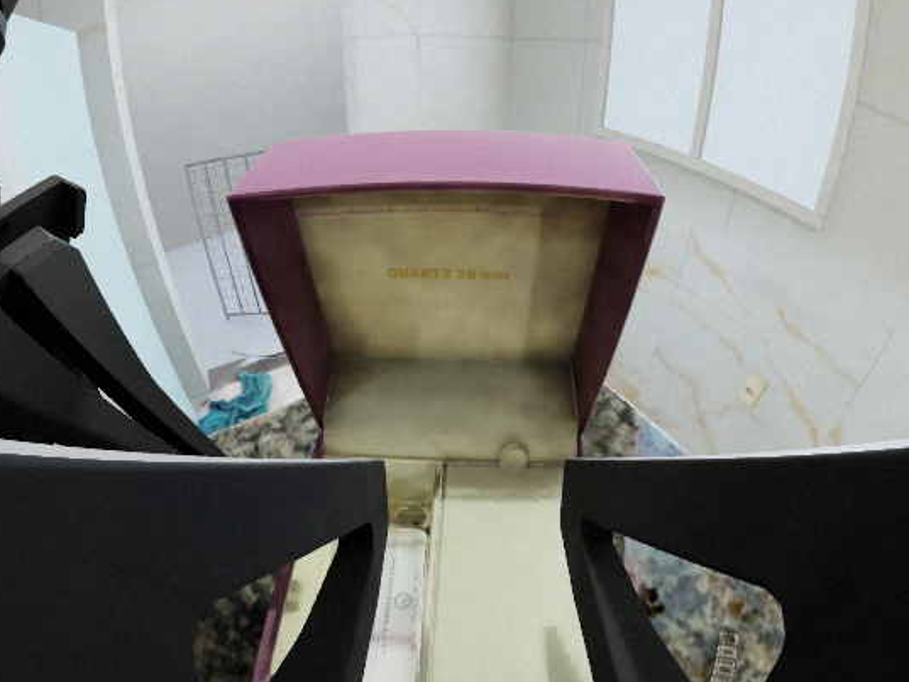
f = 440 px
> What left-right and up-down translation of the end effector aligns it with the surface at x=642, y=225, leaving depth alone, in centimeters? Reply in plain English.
The move is 4.4 centimetres right and 5.6 centimetres up.
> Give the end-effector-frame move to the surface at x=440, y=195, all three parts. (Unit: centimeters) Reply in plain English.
About 0.9 centimetres left, 6.8 centimetres up and 6.2 centimetres forward.
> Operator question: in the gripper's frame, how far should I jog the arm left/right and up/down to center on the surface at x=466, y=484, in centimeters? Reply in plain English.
To center the surface at x=466, y=484 on the tool axis, the gripper moves 0.1 centimetres left and 3.4 centimetres down.
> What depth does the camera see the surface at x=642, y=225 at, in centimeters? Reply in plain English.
That's 10.3 centimetres.
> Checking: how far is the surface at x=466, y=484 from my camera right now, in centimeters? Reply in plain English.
Depth: 16.3 centimetres.
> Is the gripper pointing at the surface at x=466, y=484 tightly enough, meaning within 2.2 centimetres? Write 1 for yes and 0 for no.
0
